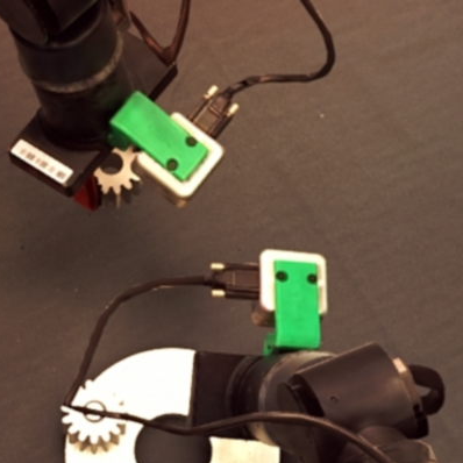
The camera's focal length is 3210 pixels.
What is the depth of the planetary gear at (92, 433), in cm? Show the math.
Actual size ≈ 3.7 cm
Edges: (63, 427), (119, 440)
Size in pixels = sqrt((119 - 63)^2 + (440 - 427)^2) = 57 px
Depth = focal length * actual size / size in pixels = 3210 * 3.7 / 57 = 208.4 cm
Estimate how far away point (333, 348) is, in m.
2.099
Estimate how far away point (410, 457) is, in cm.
174.8
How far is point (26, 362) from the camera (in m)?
2.082
